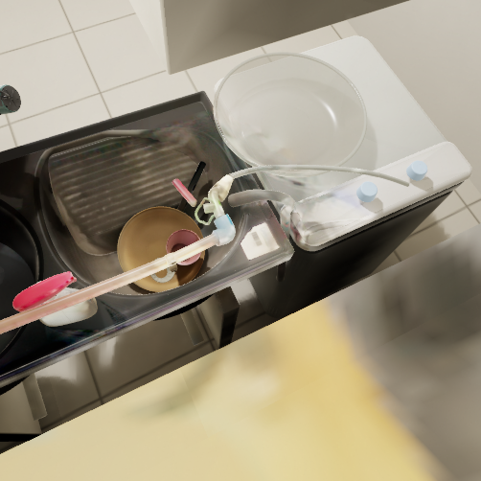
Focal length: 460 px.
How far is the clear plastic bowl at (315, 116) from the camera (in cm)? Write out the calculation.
Physical span: about 42.1 cm
Opposite edges: (213, 109), (366, 109)
Apparent span = 366 - 213 = 153 px
Depth = focal length * physical span / apparent span = 460 * 42.1 / 153 = 126.6 cm
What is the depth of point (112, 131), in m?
1.25
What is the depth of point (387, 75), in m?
1.44
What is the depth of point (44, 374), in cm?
176.8
